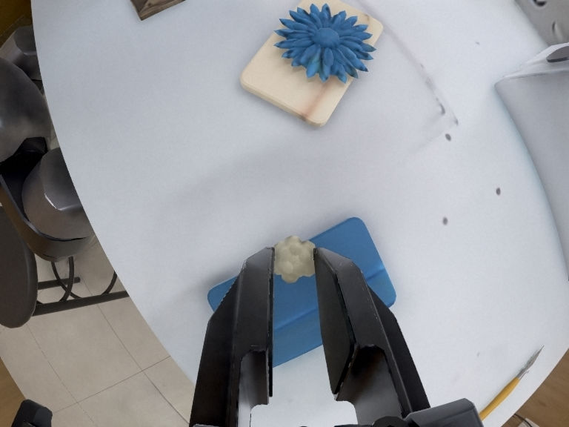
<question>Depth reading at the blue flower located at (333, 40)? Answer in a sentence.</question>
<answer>The distance between the lens and the blue flower located at (333, 40) is 0.132m.</answer>
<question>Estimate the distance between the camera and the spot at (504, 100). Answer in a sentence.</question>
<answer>The camera sees the spot at (504, 100) at a depth of 0.154m.</answer>
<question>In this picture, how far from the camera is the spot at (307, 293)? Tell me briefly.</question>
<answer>The camera is separated from the spot at (307, 293) by 0.139m.</answer>
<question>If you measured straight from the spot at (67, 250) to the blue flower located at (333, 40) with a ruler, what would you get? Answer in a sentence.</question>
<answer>As the crow flies, the spot at (67, 250) to the blue flower located at (333, 40) is 0.291m.</answer>
